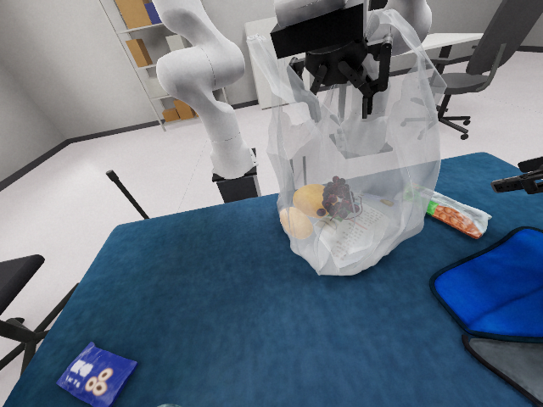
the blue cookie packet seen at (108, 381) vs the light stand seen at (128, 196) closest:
the blue cookie packet
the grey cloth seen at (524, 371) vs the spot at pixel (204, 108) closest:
the grey cloth seen at (524, 371)
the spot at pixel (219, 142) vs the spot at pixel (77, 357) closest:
the spot at pixel (77, 357)
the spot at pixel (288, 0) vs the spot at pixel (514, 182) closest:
the spot at pixel (288, 0)
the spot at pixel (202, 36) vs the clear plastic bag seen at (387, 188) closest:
the clear plastic bag seen at (387, 188)
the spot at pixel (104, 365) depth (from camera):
345 mm
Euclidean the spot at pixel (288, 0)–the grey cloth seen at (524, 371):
529 mm
